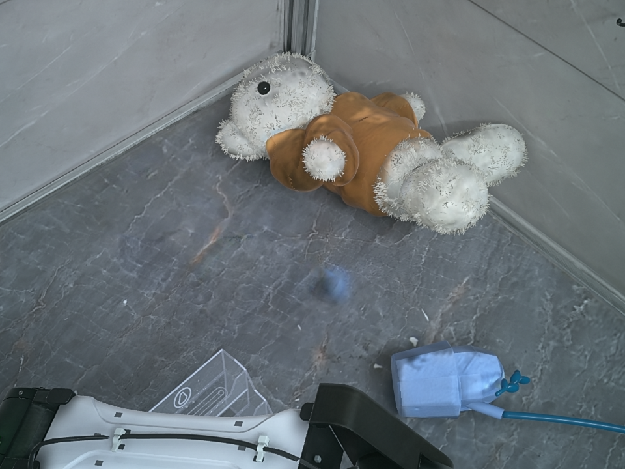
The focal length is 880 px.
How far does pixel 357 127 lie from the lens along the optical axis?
922mm

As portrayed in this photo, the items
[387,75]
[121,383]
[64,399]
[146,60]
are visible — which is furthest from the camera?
[387,75]

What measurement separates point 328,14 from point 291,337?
44.5 centimetres

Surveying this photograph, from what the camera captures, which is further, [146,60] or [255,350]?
[146,60]

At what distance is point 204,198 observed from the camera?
965mm

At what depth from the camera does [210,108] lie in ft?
3.45

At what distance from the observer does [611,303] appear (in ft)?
3.06

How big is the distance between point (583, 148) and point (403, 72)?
0.25 metres

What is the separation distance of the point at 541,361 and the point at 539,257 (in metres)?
0.13

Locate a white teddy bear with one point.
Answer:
[287,89]

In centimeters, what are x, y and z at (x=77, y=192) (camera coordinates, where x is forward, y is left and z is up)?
(96.0, 25.8, 4.6)

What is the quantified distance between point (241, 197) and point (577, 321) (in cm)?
37.9

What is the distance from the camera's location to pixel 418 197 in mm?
840

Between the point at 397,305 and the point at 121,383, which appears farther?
the point at 397,305

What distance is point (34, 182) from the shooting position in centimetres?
97.3

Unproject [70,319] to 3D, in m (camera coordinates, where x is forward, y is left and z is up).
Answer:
(0.861, 0.238, -0.084)

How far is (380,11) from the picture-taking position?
1029mm

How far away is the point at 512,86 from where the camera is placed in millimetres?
942
